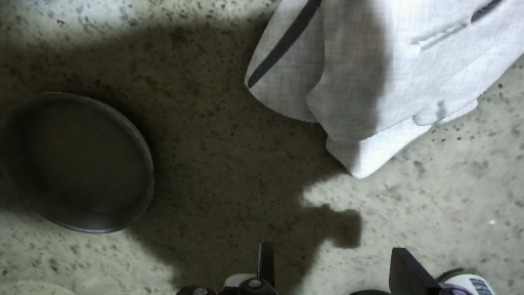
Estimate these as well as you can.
how far left-right is the shallow bowl @ x=93, y=162 relative to the hand
I need it in inches.
Left 7.5 inches.

how far left-right is the spot at x=1, y=139 relative to the hand
I need it in inches.
Left 9.9 inches.

how far left-right is the spot at x=291, y=294 relative to the hand
I need it in inches.
Left 0.3 inches.

how far left-right is the spot at x=90, y=177 relative to the hand
I need it in inches.
Left 7.8 inches.

Along the gripper's pointing direction, would the spot at x=1, y=139 lie beyond a 7 inches advance?
No.

How far does the hand need to go straight ahead to be even with the spot at x=90, y=177 in inches?
5.5 inches.

